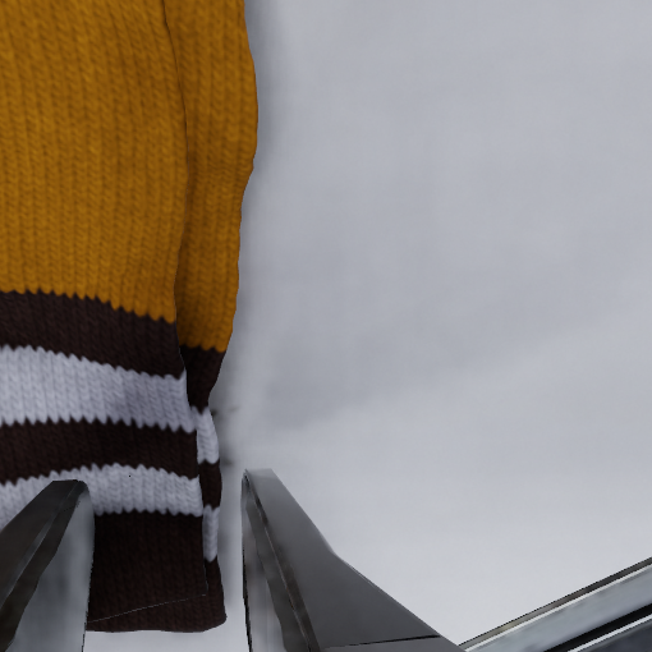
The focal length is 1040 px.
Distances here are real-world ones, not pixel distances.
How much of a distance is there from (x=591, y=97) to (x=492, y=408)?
0.05 m

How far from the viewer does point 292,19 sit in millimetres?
129

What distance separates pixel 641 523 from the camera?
179 millimetres

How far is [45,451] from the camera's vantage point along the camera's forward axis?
0.497ft

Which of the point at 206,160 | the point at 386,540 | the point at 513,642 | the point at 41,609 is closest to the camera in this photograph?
the point at 41,609

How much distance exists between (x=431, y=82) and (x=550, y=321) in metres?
0.04

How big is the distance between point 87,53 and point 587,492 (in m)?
0.11

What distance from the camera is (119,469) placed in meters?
0.16

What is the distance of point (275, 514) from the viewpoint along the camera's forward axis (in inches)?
4.82

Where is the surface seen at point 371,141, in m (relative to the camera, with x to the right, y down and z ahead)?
(0.006, -0.024, 0.138)

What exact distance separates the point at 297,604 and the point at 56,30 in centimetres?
6.8

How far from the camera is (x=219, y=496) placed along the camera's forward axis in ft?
0.53

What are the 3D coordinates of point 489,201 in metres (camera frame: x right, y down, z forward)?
(0.022, -0.017, 0.145)

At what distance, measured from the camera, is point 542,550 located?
181 mm

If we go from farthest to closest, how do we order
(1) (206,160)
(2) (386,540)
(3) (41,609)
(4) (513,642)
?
(4) (513,642) → (2) (386,540) → (1) (206,160) → (3) (41,609)

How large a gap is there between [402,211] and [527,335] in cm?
2.9

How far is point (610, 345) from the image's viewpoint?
15.9cm

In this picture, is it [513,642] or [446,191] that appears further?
[513,642]

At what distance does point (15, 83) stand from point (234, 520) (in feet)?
0.27

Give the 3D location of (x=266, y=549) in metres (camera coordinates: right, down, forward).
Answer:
(-0.007, 0.025, 0.114)

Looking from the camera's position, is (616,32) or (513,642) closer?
(616,32)

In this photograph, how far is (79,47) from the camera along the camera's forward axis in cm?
11.9

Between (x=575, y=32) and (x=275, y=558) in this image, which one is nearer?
(x=275, y=558)
